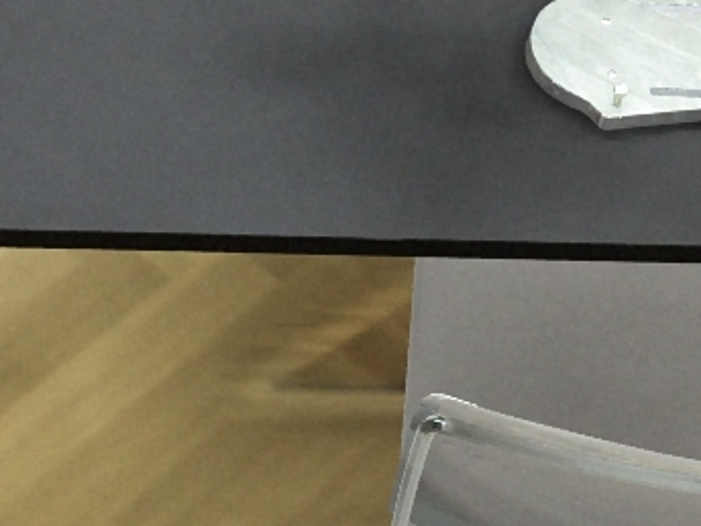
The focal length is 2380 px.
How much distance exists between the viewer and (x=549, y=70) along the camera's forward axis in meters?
2.356

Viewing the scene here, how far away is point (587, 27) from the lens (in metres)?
2.395

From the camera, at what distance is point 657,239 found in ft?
7.449

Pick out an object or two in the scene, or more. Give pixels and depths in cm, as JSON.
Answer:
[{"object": "metal plate", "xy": [661, 64], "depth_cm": 237.4}]

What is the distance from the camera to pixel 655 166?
2.323 meters

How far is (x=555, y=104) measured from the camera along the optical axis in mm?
2358

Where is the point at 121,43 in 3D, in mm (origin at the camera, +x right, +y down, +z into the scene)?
(-228, -217, 2356)

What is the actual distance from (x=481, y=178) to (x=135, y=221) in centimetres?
33.7

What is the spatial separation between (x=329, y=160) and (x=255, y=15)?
0.197 m

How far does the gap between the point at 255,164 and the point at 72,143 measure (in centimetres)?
17.7

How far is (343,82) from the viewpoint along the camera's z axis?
2351 mm

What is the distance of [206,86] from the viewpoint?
2.333 m

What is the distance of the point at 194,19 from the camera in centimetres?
238.3

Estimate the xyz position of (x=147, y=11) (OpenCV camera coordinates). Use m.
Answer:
(-0.204, -0.253, 2.384)

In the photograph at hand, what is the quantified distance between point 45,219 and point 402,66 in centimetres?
40.0
